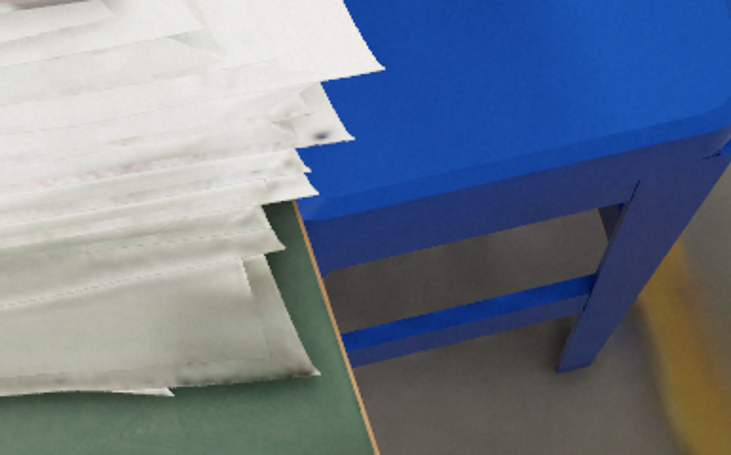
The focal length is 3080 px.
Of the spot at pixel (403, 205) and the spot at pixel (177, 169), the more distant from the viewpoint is the spot at pixel (403, 205).
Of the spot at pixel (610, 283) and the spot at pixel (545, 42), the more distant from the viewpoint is the spot at pixel (610, 283).
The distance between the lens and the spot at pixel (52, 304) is 112.3cm.
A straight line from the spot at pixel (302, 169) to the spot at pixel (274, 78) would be 4.4cm long.
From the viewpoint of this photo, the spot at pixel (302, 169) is 114.7cm away.
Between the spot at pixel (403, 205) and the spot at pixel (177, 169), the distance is 39.1cm.
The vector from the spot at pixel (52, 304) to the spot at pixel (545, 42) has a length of 47.7cm.
